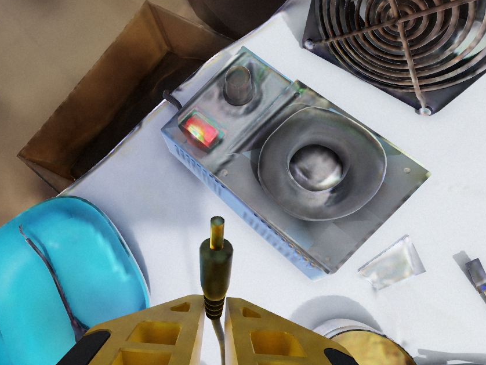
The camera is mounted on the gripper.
End to end, the small silvery rectangle near column 406, row 256 spans about 0.04 m.
A gripper closing on the blue solder pot near column 282, row 141 needs an opening of about 0.10 m.
The physical length of the blue solder pot near column 282, row 141 comes to roughly 0.15 m.
The depth of the cable near column 73, row 322 is 0.22 m.
